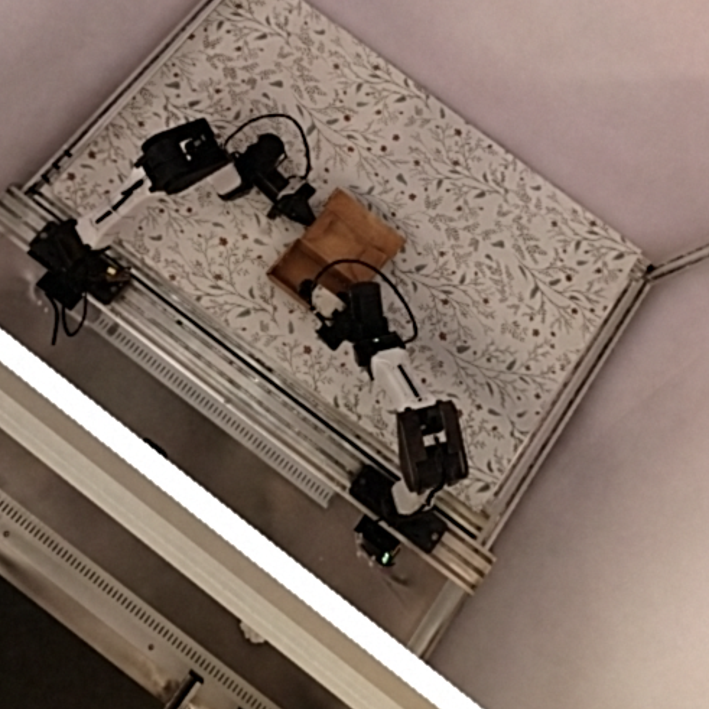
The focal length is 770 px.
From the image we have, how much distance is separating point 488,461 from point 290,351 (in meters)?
0.467

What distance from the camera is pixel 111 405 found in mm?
1504

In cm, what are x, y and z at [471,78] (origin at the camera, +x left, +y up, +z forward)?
(-24.9, 58.7, 159.0)

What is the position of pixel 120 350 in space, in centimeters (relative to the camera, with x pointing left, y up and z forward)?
(46.7, 1.0, 152.0)

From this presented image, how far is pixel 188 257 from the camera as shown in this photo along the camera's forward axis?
1.567 m

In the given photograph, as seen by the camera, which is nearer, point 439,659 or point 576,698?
point 576,698

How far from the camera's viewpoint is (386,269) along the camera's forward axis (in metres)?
1.638

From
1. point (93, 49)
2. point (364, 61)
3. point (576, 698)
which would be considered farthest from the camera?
point (364, 61)

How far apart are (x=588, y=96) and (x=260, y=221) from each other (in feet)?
2.292

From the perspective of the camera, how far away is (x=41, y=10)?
1.203 meters

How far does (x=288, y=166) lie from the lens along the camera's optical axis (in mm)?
1631

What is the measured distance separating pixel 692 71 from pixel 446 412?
0.687m

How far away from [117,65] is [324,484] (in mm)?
979

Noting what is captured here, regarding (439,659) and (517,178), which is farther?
(517,178)

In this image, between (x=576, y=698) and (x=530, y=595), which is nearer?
(x=576, y=698)

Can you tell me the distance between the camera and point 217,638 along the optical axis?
1.484 meters

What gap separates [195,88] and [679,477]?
1.208m

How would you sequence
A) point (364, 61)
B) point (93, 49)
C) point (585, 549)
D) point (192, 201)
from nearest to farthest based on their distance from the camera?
point (585, 549) < point (93, 49) < point (192, 201) < point (364, 61)

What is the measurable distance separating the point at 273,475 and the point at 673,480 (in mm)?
730

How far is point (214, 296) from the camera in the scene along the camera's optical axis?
1.566m

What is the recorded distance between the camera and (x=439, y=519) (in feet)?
5.115

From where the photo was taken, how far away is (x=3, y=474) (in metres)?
1.453

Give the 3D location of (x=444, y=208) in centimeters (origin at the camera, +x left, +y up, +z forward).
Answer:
(-19.8, 32.4, 168.0)
